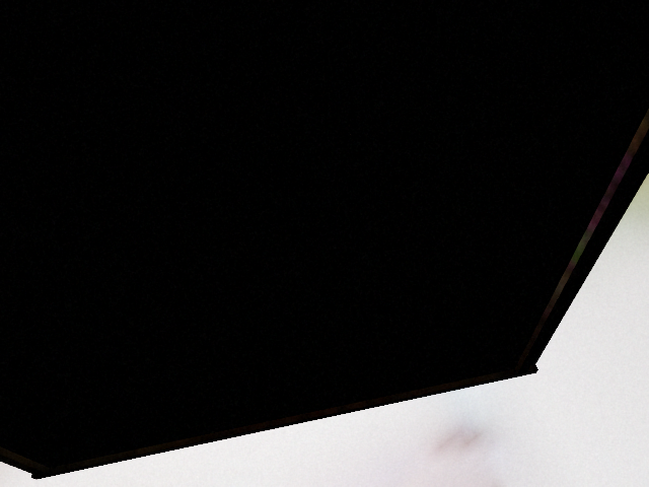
| sensor-to-pixel (188,441) distance | 2.52 metres. |
| farther target (pixel (566,299), pixel (627,174)) | Pixel (566,299). |
| pixel (576,264) range from camera | 1.75 metres. |
| camera range to pixel (552,305) | 2.01 metres. |
| depth at pixel (373,405) | 2.54 metres. |
| pixel (142,450) z distance from camera | 2.51 metres. |
| d(pixel (142,450), pixel (552,305)) | 2.34 metres. |
| est. distance pixel (373,405) to pixel (627,174) | 1.77 metres. |
